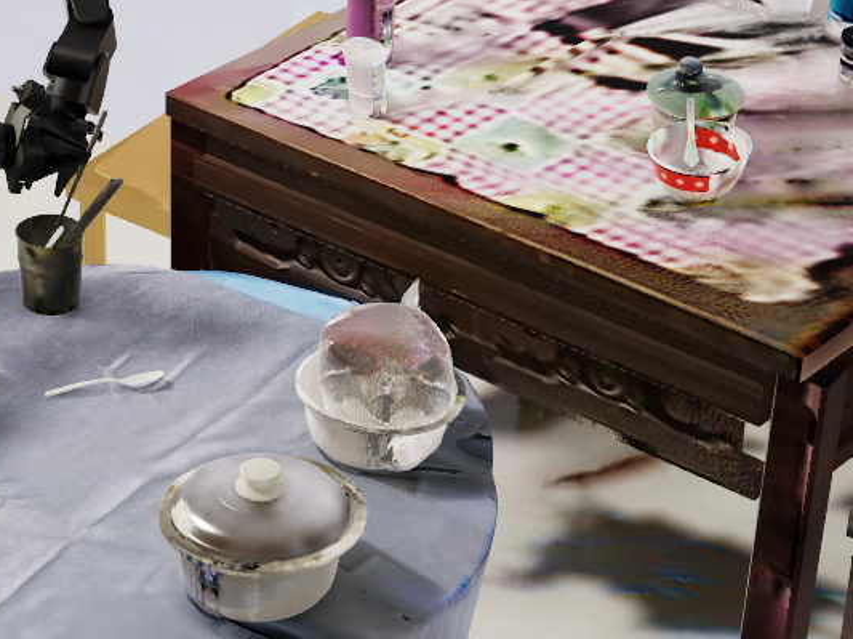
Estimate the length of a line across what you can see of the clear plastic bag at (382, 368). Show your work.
Real span ~ 15.6 cm
Edge pixels: (323, 393), (446, 342)
Apparent span = sqrt((446 - 323)**2 + (393 - 342)**2) = 133 px
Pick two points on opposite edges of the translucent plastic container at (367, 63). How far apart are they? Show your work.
Real span ~ 10.0 cm
Edge pixels: (364, 38), (364, 116)
Apparent span = 116 - 38 = 78 px
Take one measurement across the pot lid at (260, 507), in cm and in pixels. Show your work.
Real span ~ 19.7 cm
Edge pixels: (170, 507), (350, 507)
Apparent span = 350 - 170 = 180 px
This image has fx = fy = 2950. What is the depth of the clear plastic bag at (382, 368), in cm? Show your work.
Depth = focal length * real span / apparent span = 2950 * 15.6 / 133 = 346.0 cm
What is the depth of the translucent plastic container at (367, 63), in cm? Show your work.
Depth = focal length * real span / apparent span = 2950 * 10.0 / 78 = 378.2 cm
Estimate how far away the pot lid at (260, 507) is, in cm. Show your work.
Depth = focal length * real span / apparent span = 2950 * 19.7 / 180 = 322.9 cm
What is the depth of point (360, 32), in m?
3.92
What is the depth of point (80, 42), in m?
3.88
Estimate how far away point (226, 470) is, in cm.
325.5
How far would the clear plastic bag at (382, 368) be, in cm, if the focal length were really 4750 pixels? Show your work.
Depth = focal length * real span / apparent span = 4750 * 15.6 / 133 = 557.1 cm
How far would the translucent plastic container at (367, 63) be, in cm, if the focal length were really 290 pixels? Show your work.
Depth = focal length * real span / apparent span = 290 * 10.0 / 78 = 37.2 cm
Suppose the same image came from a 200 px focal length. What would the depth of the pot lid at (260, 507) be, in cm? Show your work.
Depth = focal length * real span / apparent span = 200 * 19.7 / 180 = 21.9 cm
